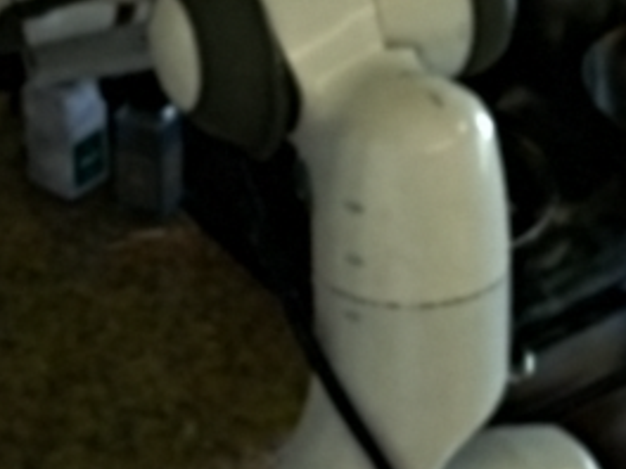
What's the range from the camera to the spice bottle at (157, 193)?
Its depth is about 1.60 m.
From the camera's point of view, is the spot at pixel (333, 79) or the spot at pixel (525, 162) farther away?
The more distant is the spot at pixel (525, 162).
What depth would a depth sensor at the camera report for the spot at pixel (264, 283)?
It's 1.56 m away.
